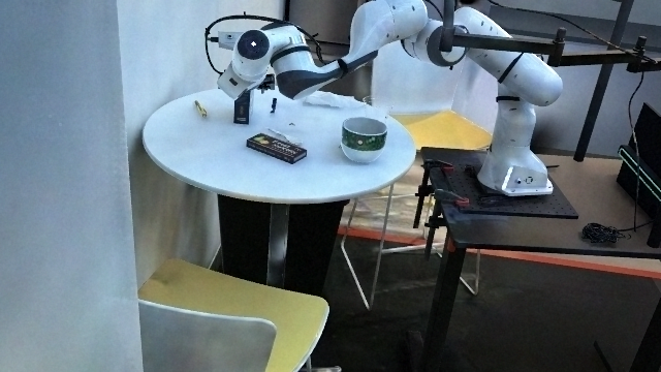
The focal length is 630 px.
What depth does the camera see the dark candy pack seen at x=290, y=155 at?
1.63 m
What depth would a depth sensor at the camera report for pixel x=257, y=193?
1.48 m
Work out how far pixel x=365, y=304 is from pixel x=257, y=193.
1.47 m
